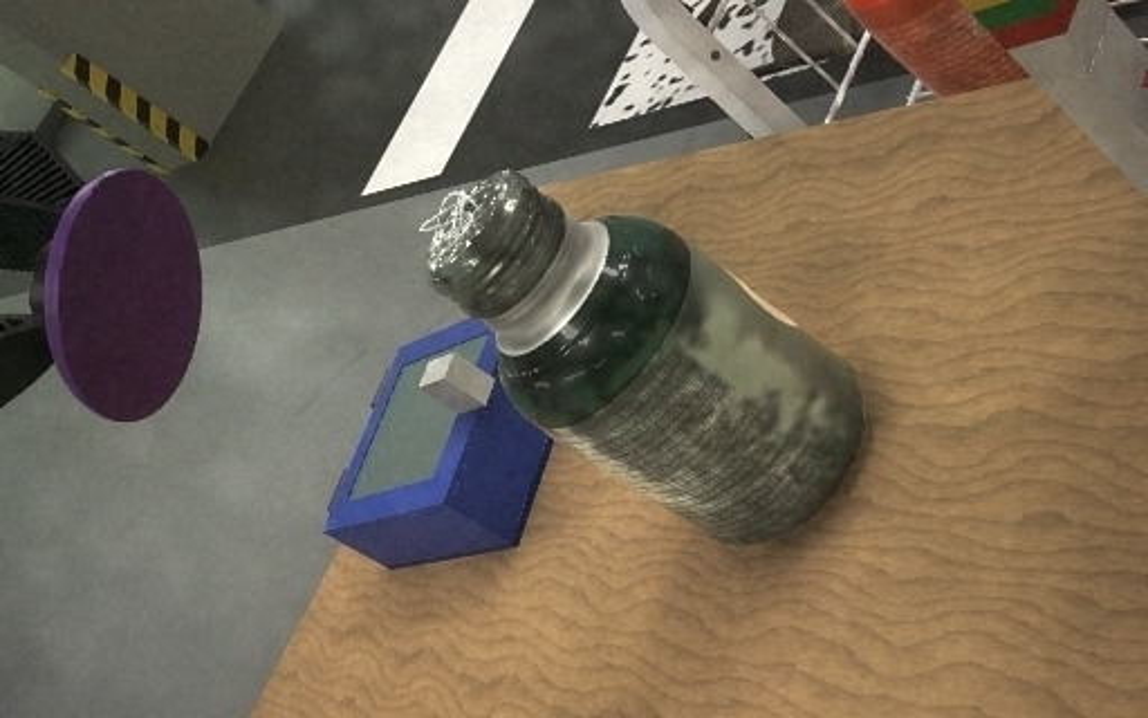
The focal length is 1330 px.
Could you tell me whether the bottle at (622, 400) would fit into a gap 10 centimeters wide? Answer yes or no.

Yes.

How far is the bottle at (622, 400) from me, looking through this camera?

I'd say 34.8 centimeters.

Nearer to camera: the tin at (471, 445), or the disc?

Should be the disc.

